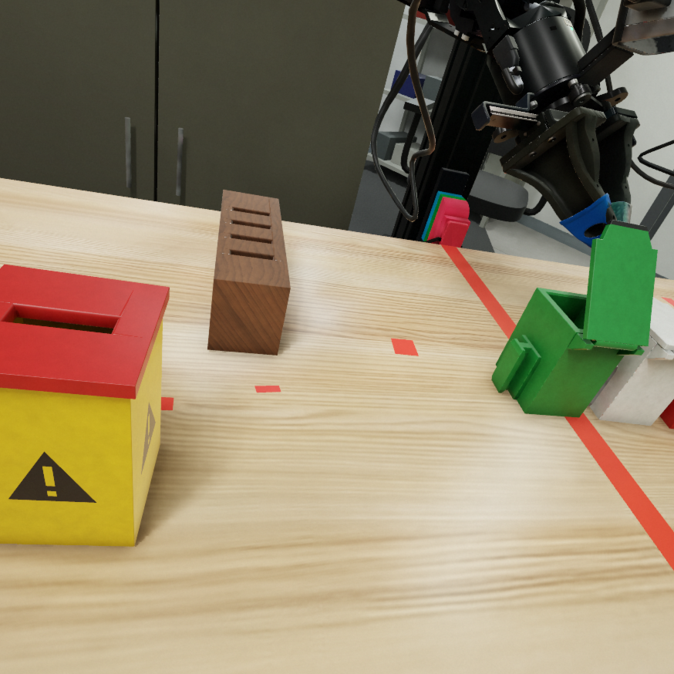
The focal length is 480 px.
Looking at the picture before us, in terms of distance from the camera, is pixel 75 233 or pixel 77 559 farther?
pixel 75 233

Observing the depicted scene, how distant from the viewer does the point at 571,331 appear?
0.301m

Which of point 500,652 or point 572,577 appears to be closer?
point 500,652

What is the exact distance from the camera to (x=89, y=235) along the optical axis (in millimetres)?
401

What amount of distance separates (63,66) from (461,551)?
3.528 ft

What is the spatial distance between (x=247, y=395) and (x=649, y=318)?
0.253 meters

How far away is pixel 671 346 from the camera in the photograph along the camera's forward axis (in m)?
0.304

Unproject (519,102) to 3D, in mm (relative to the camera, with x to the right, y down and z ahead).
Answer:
(119, -153, 313)

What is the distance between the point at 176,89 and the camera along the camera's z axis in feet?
3.146

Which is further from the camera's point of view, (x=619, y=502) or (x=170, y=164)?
(x=170, y=164)

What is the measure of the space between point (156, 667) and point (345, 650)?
0.070m

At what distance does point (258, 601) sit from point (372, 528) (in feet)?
0.213

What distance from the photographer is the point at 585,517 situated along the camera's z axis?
27.4 centimetres

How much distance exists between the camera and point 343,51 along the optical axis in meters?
0.958

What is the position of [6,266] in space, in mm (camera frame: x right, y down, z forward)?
(-125, -27, 184)

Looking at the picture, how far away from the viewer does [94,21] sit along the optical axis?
2.883 ft

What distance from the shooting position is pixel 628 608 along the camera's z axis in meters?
0.233
